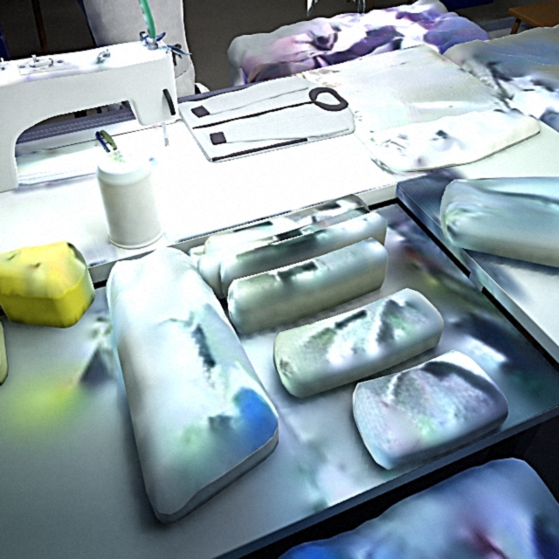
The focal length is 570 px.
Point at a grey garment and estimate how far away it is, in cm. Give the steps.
Location: (258, 106)
Edges: (190, 133), (345, 99)
Apparent span = √((345 − 190)² + (133 − 99)²) = 159 px
Physical span ≈ 38.6 cm
Distance from the camera = focal length × physical span ÷ apparent span = 570 × 38.6 ÷ 159 = 138.4 cm
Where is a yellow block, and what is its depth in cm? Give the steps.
Location: (58, 297)
Edges: (47, 244), (47, 326)
Apparent span = 326 − 244 = 82 px
Physical span ≈ 13.6 cm
Distance from the camera = focal length × physical span ÷ apparent span = 570 × 13.6 ÷ 82 = 94.5 cm
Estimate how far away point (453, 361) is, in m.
0.827
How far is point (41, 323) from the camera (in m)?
0.950
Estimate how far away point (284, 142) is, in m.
1.249
